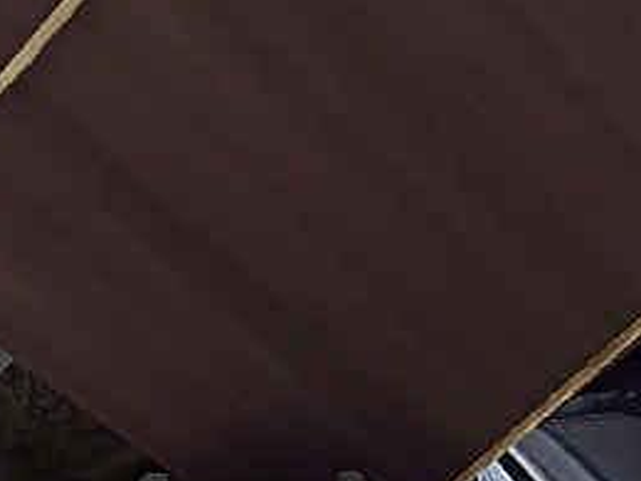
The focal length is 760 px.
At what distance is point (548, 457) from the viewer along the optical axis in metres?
0.59

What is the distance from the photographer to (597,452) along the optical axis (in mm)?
594

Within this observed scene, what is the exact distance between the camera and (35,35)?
0.654 feet

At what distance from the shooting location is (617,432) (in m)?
0.61
